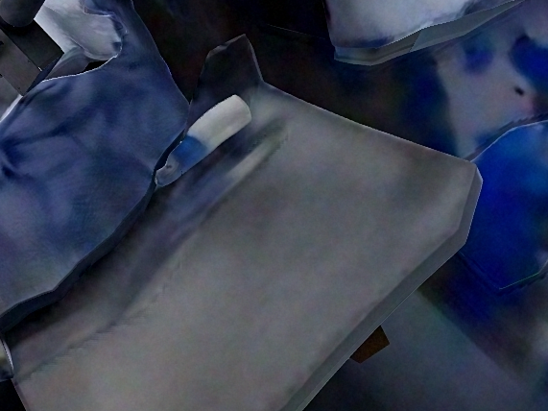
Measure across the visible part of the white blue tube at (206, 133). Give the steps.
Physical size: about 15.2 cm
Edges: (171, 161), (246, 103)
Size in pixels = sqrt((246 - 171)^2 + (161 - 103)^2) = 95 px
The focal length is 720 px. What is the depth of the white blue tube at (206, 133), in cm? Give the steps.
Distance = focal length * physical size / size in pixels = 720 * 15.2 / 95 = 115.2 cm
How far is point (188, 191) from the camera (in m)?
1.213
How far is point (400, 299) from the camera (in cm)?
85.8
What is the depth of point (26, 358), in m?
1.093
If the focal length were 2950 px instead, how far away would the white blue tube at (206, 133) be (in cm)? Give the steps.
Distance = focal length * physical size / size in pixels = 2950 * 15.2 / 95 = 472.0 cm
